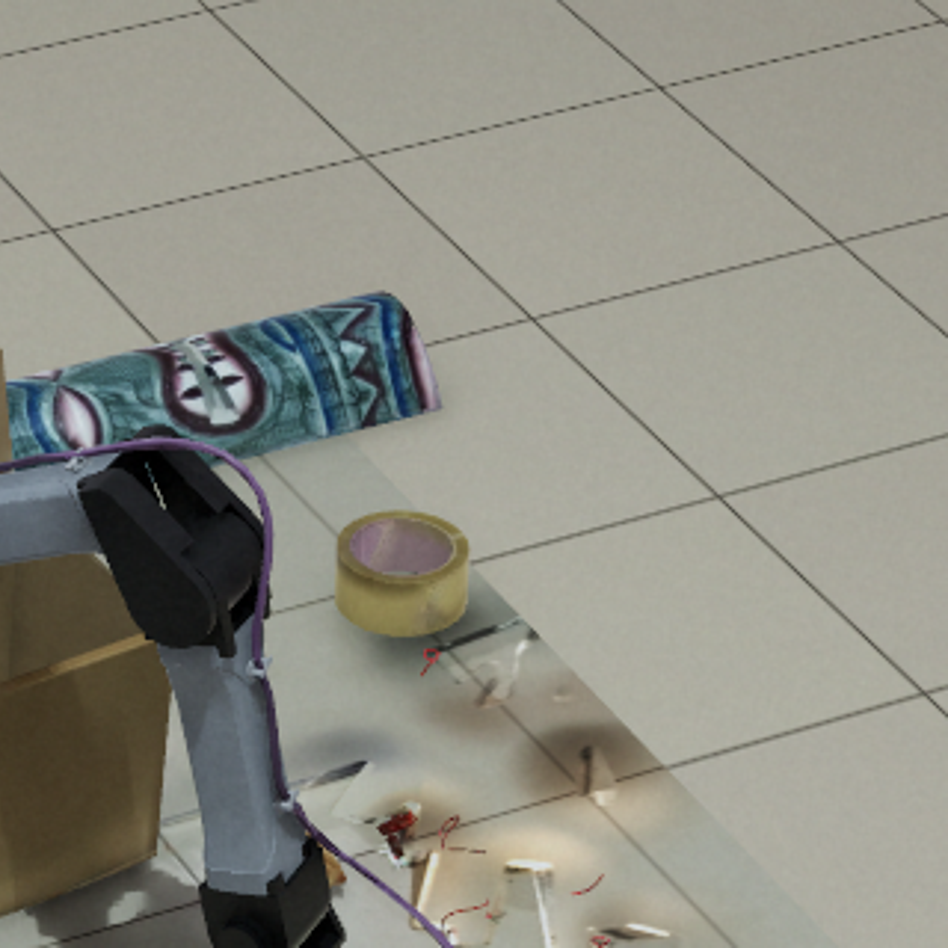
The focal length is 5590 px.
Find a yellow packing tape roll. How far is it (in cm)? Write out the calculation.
Location: (442, 573)
Edge pixels: (335, 573), (467, 573)
Size in pixels = 467 - 335 = 132 px
True size: about 10.1 cm
Depth = focal length * true size / size in pixels = 5590 * 10.1 / 132 = 427.7 cm
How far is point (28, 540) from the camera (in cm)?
370.5
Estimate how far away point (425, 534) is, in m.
4.338
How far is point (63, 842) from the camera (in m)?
3.975
